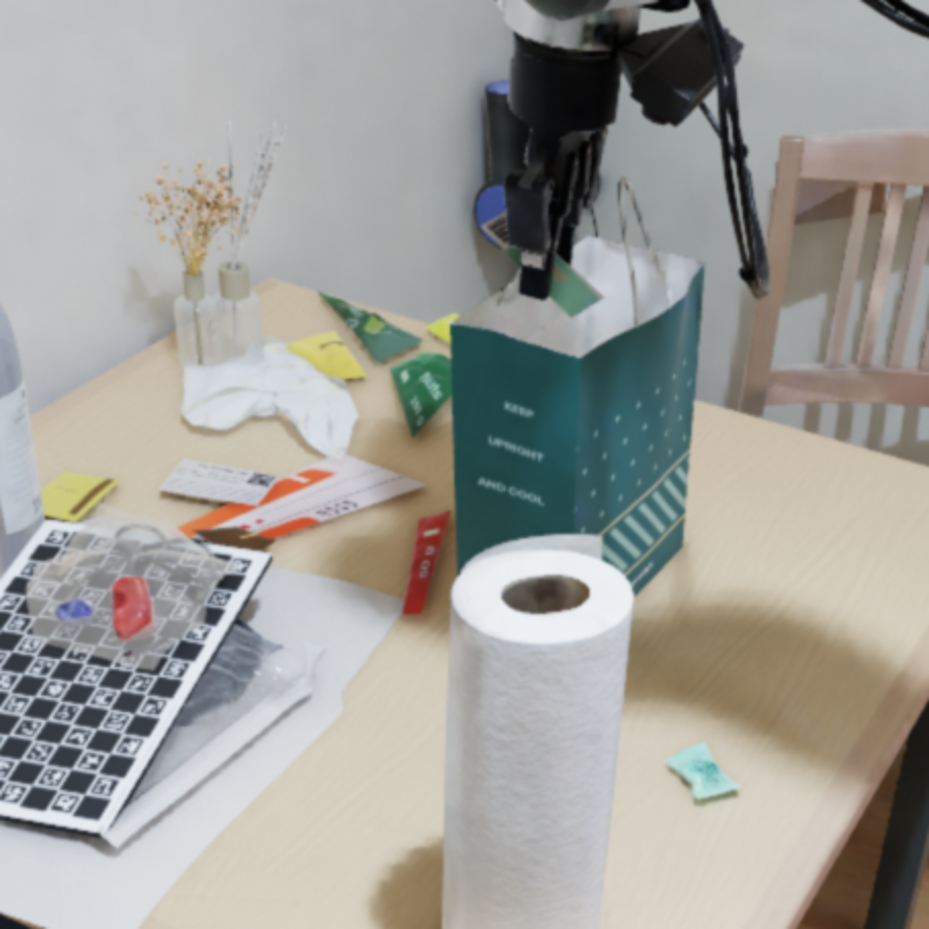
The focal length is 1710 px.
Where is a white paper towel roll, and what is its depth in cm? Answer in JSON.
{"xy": [524, 770], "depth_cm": 98.4}
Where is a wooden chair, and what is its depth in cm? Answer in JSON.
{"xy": [827, 174], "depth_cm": 206.6}
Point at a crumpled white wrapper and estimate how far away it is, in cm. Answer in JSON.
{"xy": [320, 420], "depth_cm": 165.9}
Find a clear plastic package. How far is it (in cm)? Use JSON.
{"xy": [240, 684], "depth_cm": 128.5}
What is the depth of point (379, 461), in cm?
162.9
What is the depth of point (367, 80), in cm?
200.6
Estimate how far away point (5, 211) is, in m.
1.545
